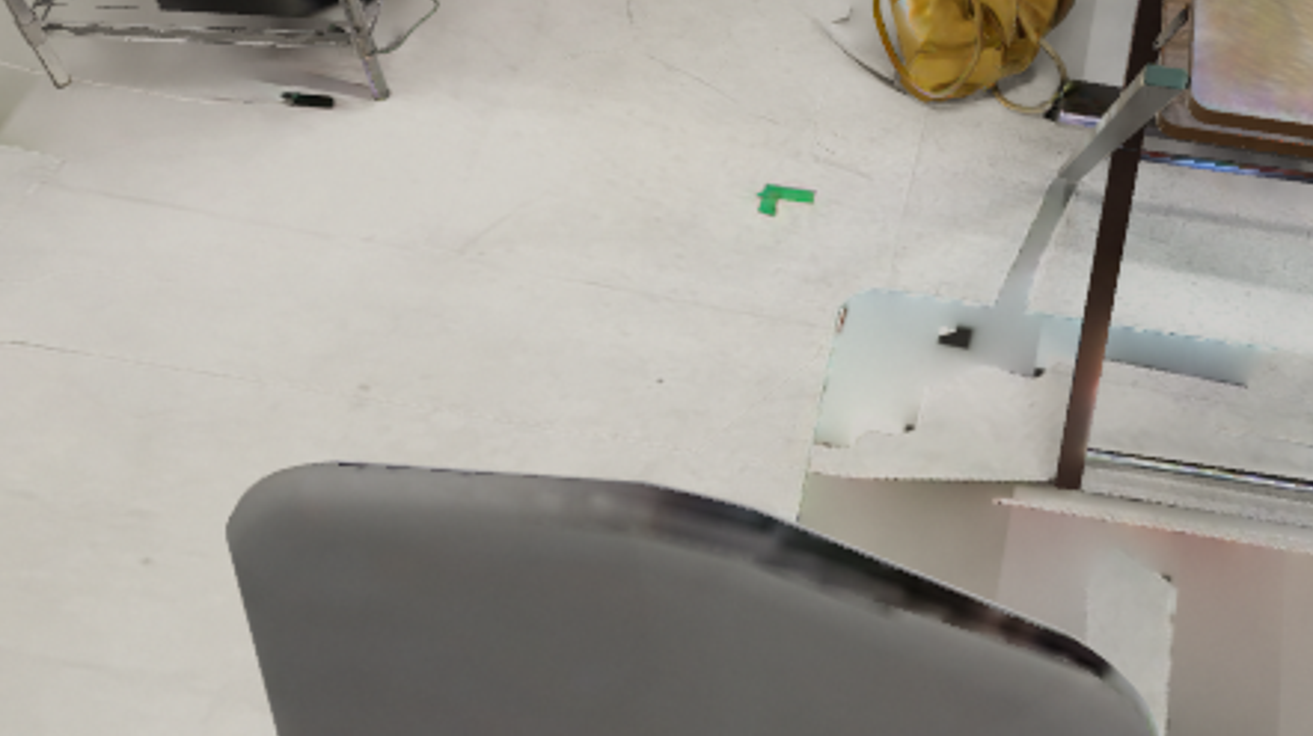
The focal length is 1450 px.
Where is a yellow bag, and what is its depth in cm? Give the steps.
Location: (966, 34)
Edge pixels: (873, 13), (1051, 30)
Size in pixels = √((1051 − 873)² + (30 − 13)²) = 179 px
Physical size ≈ 27.9 cm
Depth = focal length × physical size ÷ size in pixels = 1450 × 27.9 ÷ 179 = 226.0 cm
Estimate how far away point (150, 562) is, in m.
1.660
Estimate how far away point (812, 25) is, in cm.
222.6
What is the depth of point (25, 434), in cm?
175.2
